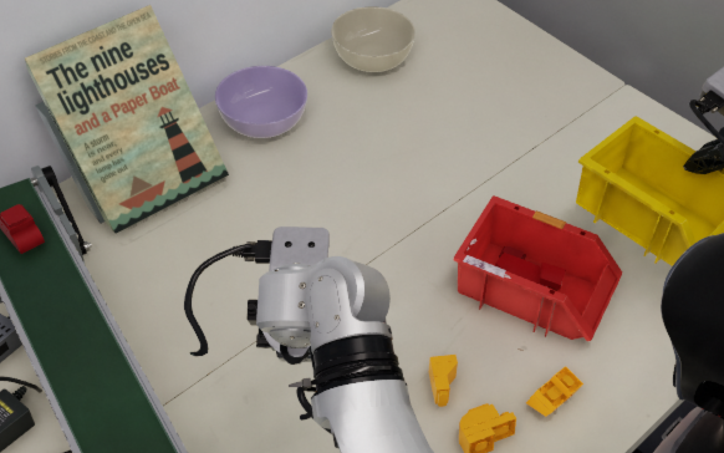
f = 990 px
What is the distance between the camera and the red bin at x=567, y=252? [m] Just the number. 1.23
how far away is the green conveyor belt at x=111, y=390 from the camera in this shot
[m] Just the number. 1.06
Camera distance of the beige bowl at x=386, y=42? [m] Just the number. 1.58
